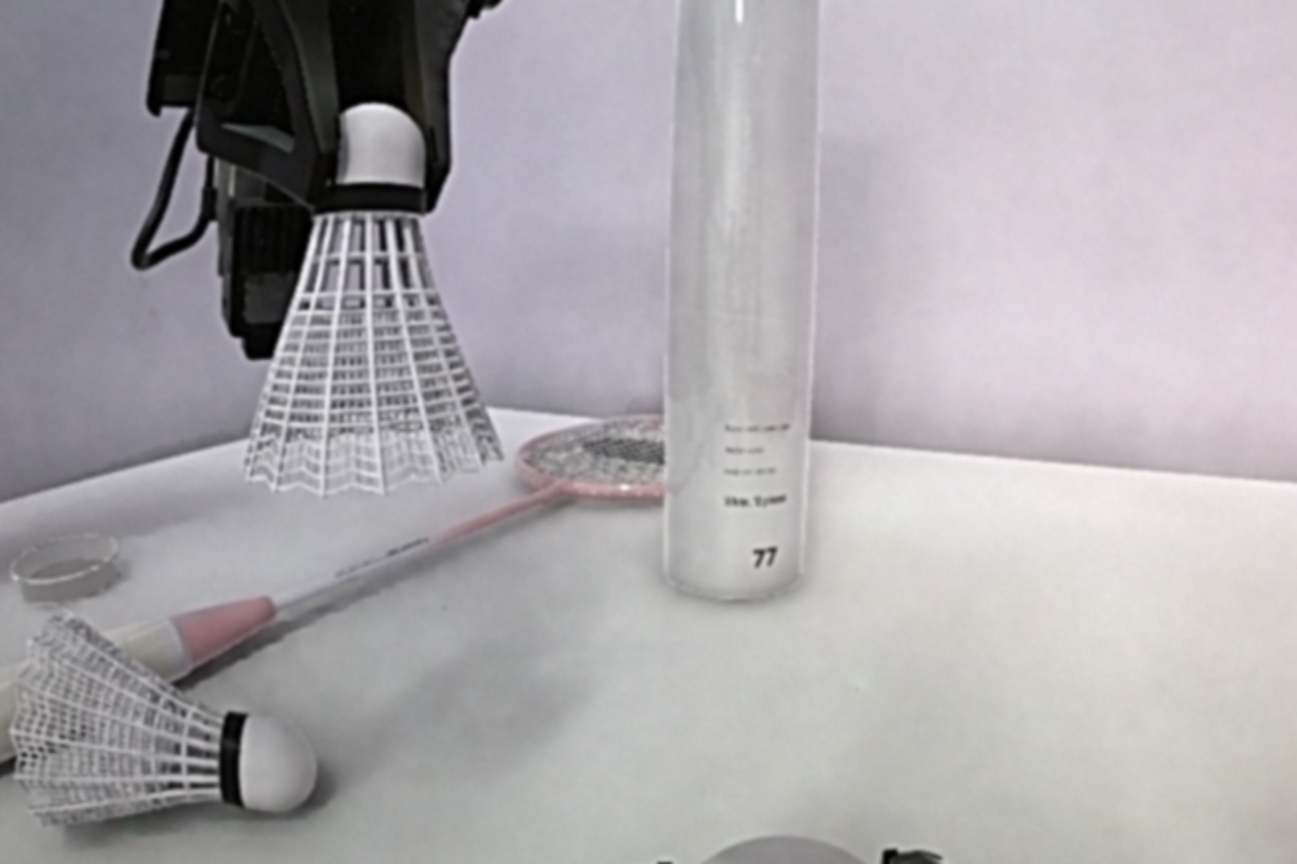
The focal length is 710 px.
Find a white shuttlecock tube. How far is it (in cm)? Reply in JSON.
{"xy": [762, 186], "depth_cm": 26.8}
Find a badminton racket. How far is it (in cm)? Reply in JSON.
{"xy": [165, 635], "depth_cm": 17.7}
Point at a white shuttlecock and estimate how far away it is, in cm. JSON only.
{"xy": [378, 153], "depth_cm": 12.4}
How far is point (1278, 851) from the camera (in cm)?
12.6
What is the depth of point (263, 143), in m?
0.131
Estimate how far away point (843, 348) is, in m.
0.617
